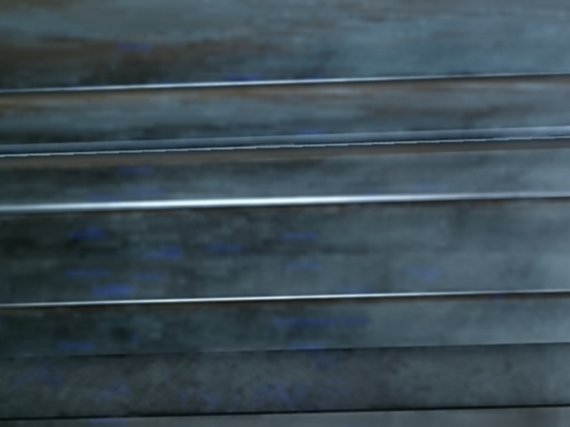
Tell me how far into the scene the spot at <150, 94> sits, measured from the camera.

1.7 in

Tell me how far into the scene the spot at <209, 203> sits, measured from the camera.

1.8 in

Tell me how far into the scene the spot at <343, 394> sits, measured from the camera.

2.0 in

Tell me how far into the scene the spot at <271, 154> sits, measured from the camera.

1.8 in

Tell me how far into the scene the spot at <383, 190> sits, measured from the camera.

1.8 in

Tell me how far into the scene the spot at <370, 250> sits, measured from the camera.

1.9 in

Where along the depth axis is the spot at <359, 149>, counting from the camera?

1.8 in

